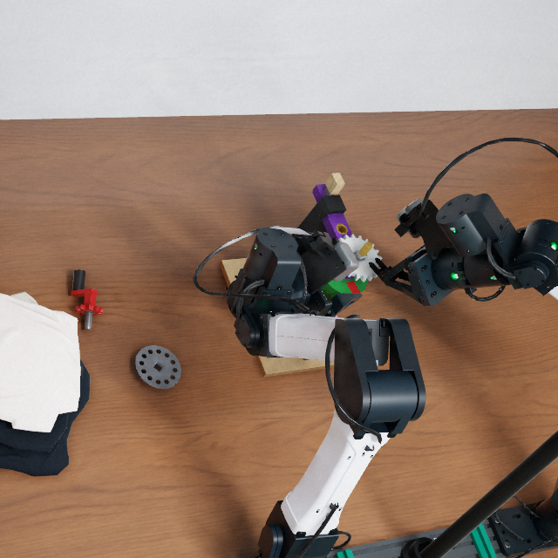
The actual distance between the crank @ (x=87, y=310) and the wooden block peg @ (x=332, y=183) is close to 0.39 metres.
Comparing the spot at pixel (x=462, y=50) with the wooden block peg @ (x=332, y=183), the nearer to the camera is the wooden block peg @ (x=332, y=183).
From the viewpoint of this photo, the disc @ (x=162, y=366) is 2.32 metres away.
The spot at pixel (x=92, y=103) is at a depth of 2.50 metres.
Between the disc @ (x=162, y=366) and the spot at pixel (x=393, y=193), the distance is 0.60 metres.
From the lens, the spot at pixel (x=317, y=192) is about 2.35 metres away.
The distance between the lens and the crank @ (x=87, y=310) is 2.31 metres.
